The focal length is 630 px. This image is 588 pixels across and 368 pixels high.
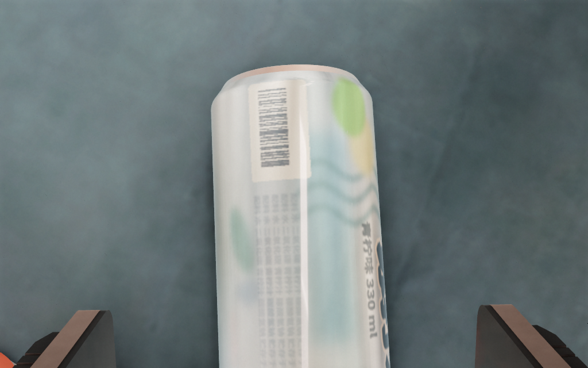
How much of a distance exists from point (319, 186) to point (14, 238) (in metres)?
0.125

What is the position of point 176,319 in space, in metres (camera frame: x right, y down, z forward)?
(-0.045, 0.051, 0.238)

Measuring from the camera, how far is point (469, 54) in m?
0.259

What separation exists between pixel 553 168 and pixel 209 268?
0.144m

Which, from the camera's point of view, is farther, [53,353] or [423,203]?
[423,203]

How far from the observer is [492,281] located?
24.7 centimetres

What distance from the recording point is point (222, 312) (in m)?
0.201

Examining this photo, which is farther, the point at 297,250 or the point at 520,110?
the point at 520,110

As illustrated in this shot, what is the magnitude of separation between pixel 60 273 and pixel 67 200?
0.091ft

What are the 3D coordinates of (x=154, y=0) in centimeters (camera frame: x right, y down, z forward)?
(-5.7, -7.4, 25.4)

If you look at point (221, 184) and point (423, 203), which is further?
point (423, 203)

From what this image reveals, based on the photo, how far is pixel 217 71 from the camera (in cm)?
25.2

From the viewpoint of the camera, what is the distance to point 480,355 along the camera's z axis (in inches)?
5.73

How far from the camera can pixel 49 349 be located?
0.122 meters

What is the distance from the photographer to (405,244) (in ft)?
0.811

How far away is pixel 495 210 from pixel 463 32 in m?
0.075

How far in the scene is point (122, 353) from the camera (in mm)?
236
